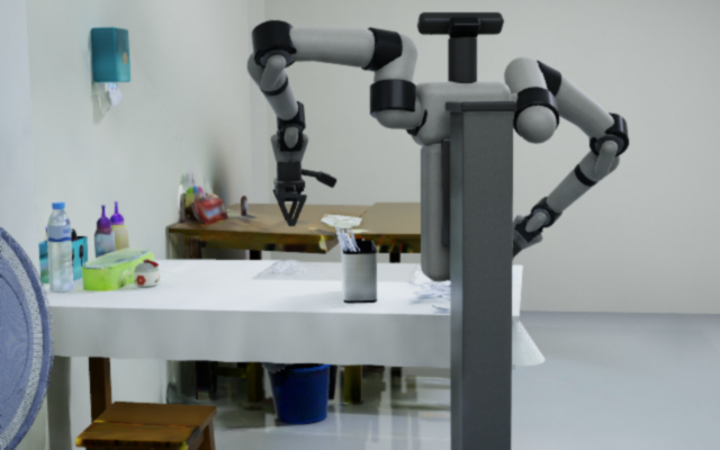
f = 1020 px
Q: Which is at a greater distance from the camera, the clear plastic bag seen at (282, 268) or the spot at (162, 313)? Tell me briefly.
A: I think the clear plastic bag seen at (282, 268).
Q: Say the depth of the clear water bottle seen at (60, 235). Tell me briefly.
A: 2.69 metres.
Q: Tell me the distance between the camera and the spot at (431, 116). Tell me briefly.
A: Roughly 2.08 metres.
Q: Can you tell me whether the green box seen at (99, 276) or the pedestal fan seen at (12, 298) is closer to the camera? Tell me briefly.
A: The pedestal fan is closer.
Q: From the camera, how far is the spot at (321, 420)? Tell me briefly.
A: About 3.93 metres.
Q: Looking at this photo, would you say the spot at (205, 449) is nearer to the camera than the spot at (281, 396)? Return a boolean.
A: True
